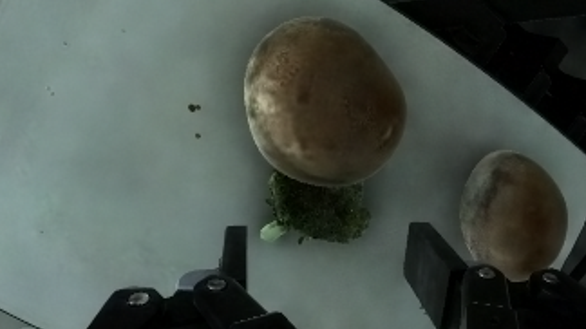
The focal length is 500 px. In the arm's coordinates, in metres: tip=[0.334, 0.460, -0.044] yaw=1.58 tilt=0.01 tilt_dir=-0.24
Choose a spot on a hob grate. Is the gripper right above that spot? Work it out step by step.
Hob grate: pixel (509, 0)
Going straight down, the gripper lands at: (318, 219)
Error right in the image: about 0.091 m
Error up in the image: about 0.090 m
Image right, in the arm's axes = (cos(yaw), sin(yaw)) = (cos(1.58), sin(1.58)) = (-0.009, 1.000)
Image up, in the arm's axes = (-sin(yaw), cos(yaw)) = (-1.000, -0.009)
Move = error right * image right + error up * image up = 0.091 * (-0.009, 1.000) + 0.090 * (-1.000, -0.009) = (-0.091, 0.090) m
Target = tip + move = (0.334, 0.460) + (-0.091, 0.090) = (0.243, 0.550) m
Distance to move = sqrt((-0.091)^2 + 0.090^2) = 0.128 m
Lined up (within 0.02 m)? 0.128 >= 0.02, so no
